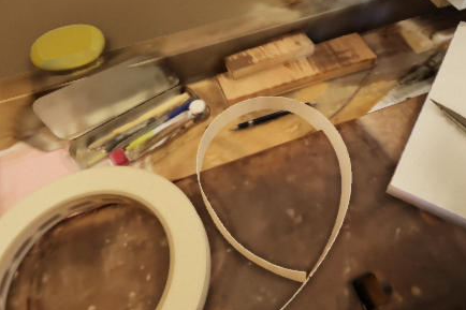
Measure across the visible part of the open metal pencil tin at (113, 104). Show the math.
Physical span: about 16.2 cm
Edge pixels: (65, 139), (165, 67)
Apparent span = sqrt((165 - 65)^2 + (139 - 67)^2) = 123 px
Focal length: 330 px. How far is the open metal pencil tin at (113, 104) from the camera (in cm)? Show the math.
Distance = focal length * physical span / apparent span = 330 * 16.2 / 123 = 43.5 cm
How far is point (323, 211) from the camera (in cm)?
33.3
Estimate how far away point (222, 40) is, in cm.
47.4
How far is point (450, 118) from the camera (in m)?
0.36
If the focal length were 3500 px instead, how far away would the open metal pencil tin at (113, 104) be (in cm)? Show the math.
Distance = focal length * physical span / apparent span = 3500 * 16.2 / 123 = 461.0 cm
